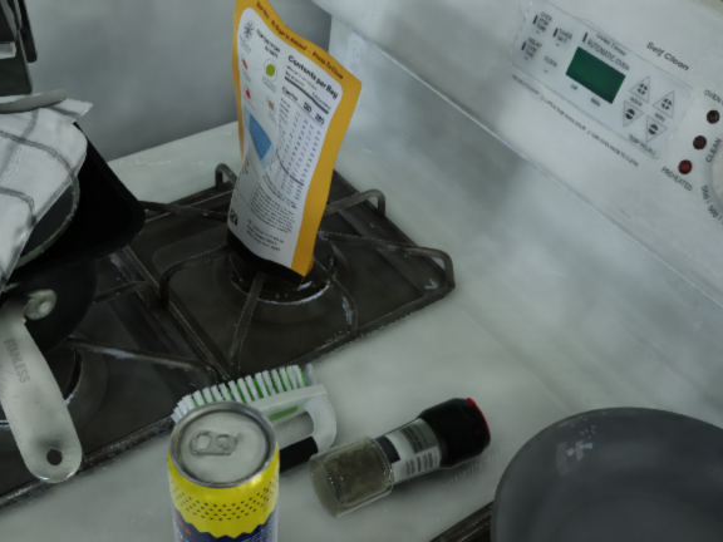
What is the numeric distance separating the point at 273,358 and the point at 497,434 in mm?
185

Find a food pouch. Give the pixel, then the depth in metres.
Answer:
[269, 232], 0.695 metres

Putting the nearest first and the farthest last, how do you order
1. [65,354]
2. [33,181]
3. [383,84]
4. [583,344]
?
[33,181] → [65,354] → [583,344] → [383,84]

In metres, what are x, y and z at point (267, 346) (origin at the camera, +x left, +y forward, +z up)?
(0.074, 0.744, -0.060)

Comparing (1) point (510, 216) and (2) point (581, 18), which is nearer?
(2) point (581, 18)

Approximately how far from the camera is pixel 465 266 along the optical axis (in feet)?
2.63

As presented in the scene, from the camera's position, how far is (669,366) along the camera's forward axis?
0.70m

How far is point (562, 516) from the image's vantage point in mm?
575

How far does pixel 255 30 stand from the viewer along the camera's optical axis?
65.5 cm

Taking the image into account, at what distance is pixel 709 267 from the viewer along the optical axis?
0.59m

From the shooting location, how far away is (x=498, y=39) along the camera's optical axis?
27.48 inches

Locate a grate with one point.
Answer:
[434, 266]

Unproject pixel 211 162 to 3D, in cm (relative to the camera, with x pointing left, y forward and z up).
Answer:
(14.0, 87.7, 10.2)

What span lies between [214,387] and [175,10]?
14.97 inches

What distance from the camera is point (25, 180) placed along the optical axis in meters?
0.56

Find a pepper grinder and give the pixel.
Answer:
[427,449]

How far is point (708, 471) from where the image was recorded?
1.940 feet

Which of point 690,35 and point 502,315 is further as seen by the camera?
point 502,315

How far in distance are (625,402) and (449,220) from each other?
229 mm

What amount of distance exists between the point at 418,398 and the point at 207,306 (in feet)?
0.65
